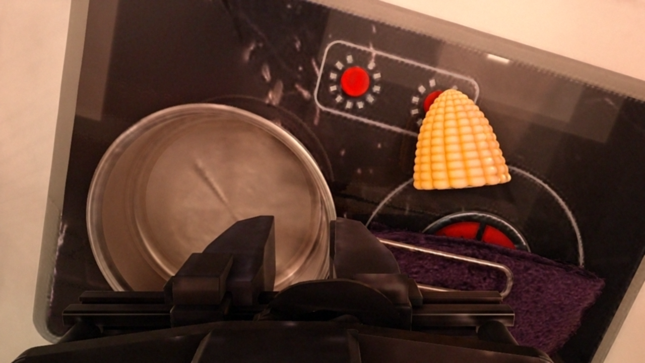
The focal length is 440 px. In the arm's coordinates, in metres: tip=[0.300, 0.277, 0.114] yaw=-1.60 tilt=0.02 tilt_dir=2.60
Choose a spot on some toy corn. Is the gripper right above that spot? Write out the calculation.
Toy corn: pixel (456, 148)
Spot straight below the gripper: (307, 199)
Error right in the picture ≈ 0.056 m
Error up in the picture ≈ 0.029 m
Picture right, in the arm's axes = (cos(yaw), sin(yaw)) = (cos(-1.60), sin(-1.60)) = (-0.029, -1.000)
Picture up, in the arm's axes = (-sin(yaw), cos(yaw)) = (1.000, -0.029)
Move = error right × picture right + error up × picture up = 0.056 × (-0.029, -1.000) + 0.029 × (1.000, -0.029) = (0.027, -0.057) m
Target = tip + move = (0.300, 0.277) + (0.027, -0.057) = (0.327, 0.220) m
Length of the move = √(0.027² + (-0.057)²) = 0.063 m
Lined up (within 0.02 m)? 0.063 ≥ 0.02, so no
